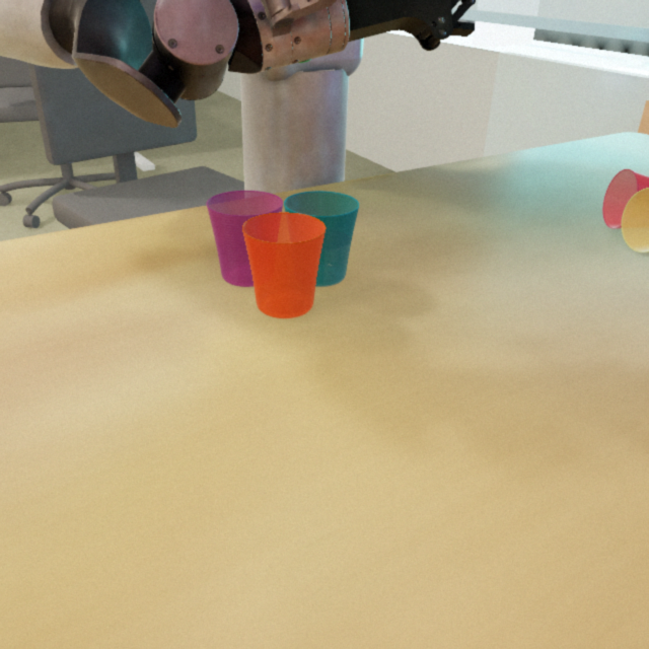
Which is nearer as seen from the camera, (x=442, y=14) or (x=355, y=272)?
(x=442, y=14)

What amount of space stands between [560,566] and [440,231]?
1.624ft

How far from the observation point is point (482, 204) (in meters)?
0.864

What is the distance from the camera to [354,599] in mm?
322

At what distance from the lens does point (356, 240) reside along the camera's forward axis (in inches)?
29.07

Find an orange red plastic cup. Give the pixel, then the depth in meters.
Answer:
(293, 257), 0.530 meters

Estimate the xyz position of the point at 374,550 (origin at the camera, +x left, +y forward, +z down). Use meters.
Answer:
(-0.028, 0.349, 0.127)

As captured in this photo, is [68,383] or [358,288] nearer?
[68,383]

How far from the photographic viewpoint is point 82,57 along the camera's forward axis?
0.453 m

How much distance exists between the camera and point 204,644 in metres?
0.299

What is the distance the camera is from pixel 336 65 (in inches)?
36.24

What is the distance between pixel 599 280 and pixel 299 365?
35.8 centimetres

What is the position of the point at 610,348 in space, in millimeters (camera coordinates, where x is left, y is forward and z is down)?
(-250, 543, 21)

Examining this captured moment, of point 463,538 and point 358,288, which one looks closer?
point 463,538

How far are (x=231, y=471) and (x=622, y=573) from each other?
0.769 feet

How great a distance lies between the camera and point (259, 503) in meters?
0.377

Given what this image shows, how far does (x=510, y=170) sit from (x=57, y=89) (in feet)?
3.653

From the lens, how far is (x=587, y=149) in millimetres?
1143
